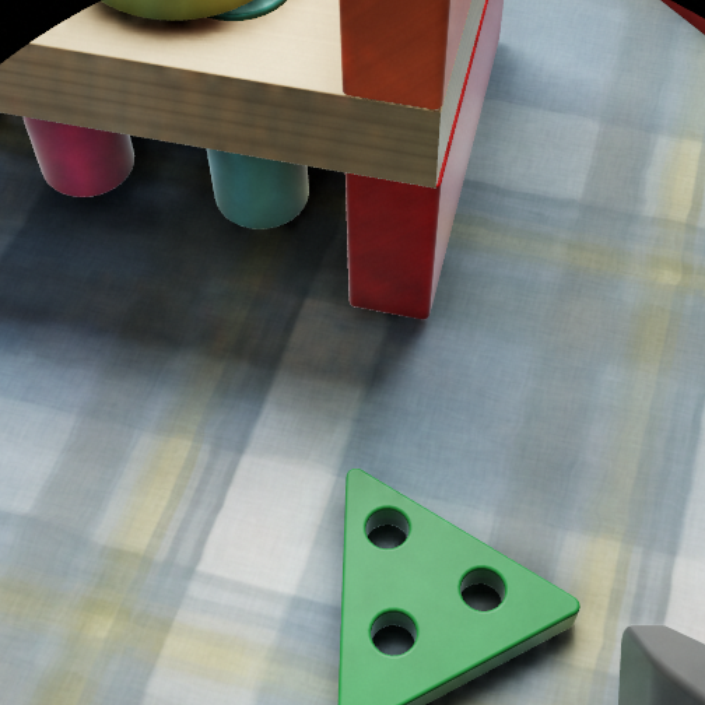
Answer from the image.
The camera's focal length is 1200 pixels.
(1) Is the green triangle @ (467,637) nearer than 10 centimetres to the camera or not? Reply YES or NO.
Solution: NO
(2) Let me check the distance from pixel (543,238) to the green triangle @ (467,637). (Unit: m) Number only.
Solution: 0.103
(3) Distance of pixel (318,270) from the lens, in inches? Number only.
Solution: 10.8
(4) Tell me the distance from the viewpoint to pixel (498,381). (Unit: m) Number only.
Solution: 0.258
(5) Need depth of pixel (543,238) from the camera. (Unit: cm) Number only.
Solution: 28.0
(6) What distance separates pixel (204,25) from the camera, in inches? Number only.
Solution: 8.8
